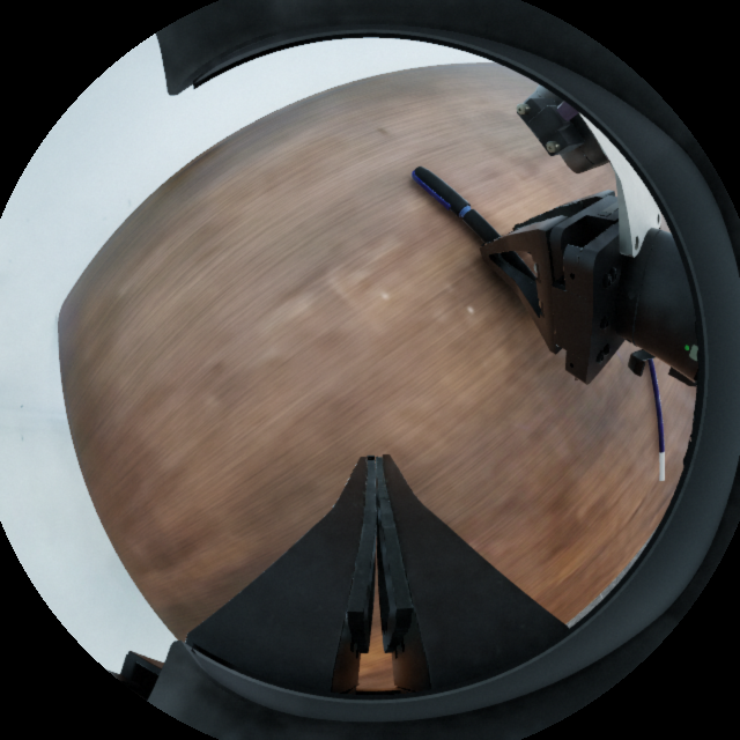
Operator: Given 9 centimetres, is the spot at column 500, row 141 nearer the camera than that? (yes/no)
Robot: No.
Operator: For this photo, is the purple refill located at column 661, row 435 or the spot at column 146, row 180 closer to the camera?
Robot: It looks like the purple refill located at column 661, row 435 is nearer.
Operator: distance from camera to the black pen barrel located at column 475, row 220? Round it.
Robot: Somewhere near 16 centimetres.
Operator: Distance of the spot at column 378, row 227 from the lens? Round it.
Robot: Its depth is about 18 centimetres.
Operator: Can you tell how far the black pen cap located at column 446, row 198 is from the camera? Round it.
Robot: 17 centimetres.
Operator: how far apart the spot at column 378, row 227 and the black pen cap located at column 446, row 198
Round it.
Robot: Just about 5 centimetres.
